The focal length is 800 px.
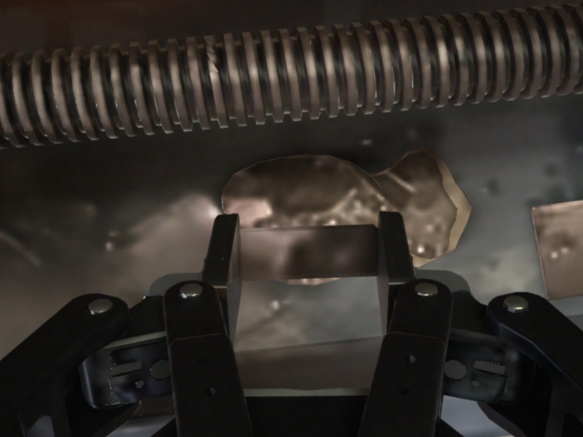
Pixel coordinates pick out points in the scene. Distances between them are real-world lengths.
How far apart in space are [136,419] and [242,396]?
253 millimetres

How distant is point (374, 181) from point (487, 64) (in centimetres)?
17.4

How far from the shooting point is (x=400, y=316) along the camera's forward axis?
0.163 m

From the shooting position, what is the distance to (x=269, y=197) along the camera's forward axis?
417 mm

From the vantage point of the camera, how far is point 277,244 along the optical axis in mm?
214

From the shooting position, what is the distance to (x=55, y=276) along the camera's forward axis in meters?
0.421

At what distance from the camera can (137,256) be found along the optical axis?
422 mm

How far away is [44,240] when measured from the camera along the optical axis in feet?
1.385

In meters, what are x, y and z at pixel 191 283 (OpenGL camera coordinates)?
(-0.022, -0.014, -0.176)

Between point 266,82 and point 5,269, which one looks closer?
point 266,82

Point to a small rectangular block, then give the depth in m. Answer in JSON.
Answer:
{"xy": [314, 253], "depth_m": 0.213}

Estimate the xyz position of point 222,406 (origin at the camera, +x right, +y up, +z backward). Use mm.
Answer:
(-11, -31, -134)

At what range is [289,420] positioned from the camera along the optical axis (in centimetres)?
14.0

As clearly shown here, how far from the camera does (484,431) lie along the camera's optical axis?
0.375 meters

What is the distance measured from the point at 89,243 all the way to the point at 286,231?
0.234 metres

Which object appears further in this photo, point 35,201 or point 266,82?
point 35,201

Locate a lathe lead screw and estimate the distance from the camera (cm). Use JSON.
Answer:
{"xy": [574, 48], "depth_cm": 25.0}

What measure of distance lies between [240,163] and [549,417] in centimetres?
29.2

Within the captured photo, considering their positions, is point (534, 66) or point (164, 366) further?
point (534, 66)
